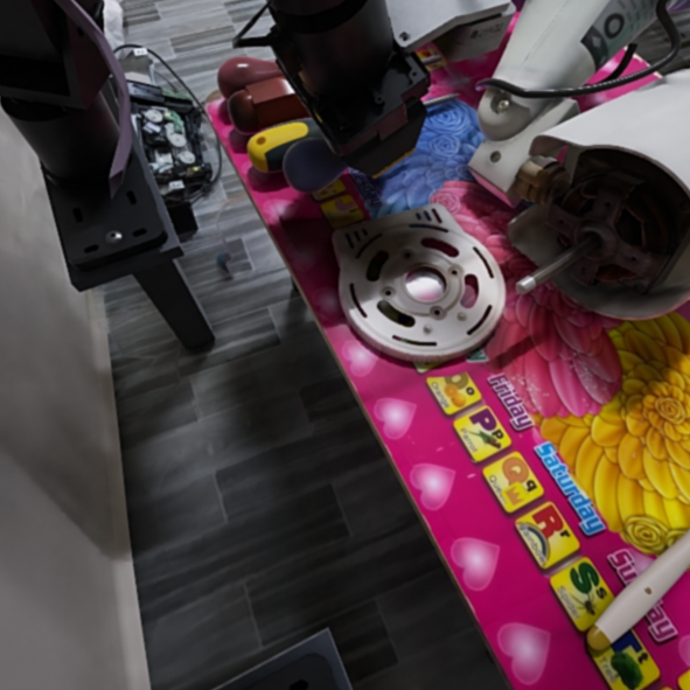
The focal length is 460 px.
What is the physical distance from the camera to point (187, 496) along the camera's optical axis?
1.837ft

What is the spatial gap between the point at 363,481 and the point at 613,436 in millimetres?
335

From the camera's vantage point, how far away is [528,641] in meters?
0.24

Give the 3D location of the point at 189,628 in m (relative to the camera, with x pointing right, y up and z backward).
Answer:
(-0.170, -0.310, -0.502)

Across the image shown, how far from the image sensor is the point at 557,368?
12.22 inches

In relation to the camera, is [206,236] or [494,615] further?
[206,236]

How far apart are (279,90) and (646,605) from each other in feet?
1.40

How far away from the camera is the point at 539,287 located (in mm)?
337

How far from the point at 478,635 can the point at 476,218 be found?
44.2cm

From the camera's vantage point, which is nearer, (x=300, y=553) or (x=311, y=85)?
(x=311, y=85)

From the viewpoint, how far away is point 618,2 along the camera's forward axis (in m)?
0.30

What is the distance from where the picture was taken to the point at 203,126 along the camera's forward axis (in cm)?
82.8

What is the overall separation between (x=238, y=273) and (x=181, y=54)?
1.787 ft

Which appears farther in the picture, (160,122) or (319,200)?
(160,122)

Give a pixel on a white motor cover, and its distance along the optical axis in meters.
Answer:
(452, 337), 0.307 meters

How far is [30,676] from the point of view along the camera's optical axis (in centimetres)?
33.9

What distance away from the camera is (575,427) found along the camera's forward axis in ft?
0.96

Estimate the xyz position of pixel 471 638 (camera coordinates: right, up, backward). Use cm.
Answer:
(13.7, -31.9, -50.3)

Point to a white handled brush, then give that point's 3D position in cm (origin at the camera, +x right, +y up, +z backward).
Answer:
[675,559], at (18.0, -11.7, -25.3)
